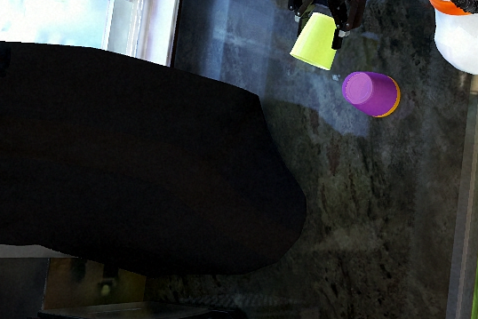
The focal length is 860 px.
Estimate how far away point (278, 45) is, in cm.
164.9
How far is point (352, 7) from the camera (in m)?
1.431
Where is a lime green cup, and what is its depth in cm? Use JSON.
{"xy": [306, 43], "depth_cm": 147.8}
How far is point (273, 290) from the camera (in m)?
1.586
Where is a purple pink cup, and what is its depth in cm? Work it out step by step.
Location: (360, 86)
Endpoints: (360, 110), (378, 73)
Apparent size = sqrt((378 - 360)^2 + (110 - 73)^2) = 41 px
Real size ≈ 6.9 cm
Depth = focal length * real size / apparent size = 860 * 6.9 / 41 = 144.7 cm
